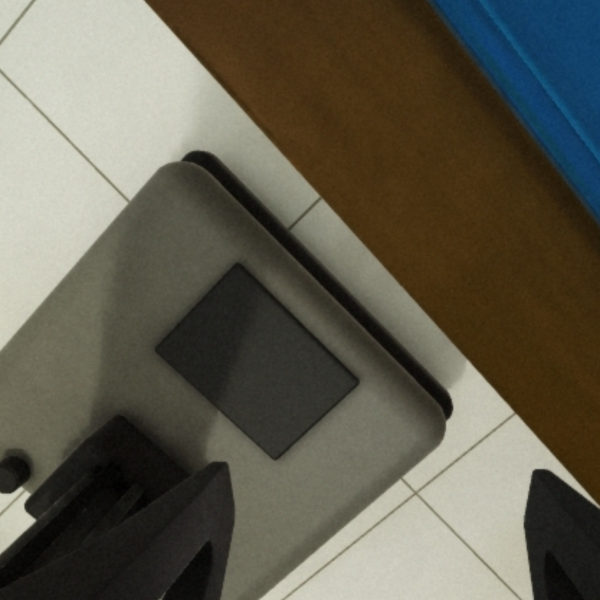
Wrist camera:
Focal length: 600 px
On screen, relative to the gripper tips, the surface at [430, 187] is higher.
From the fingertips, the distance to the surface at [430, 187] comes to 7 centimeters.
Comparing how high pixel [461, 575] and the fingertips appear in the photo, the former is lower.
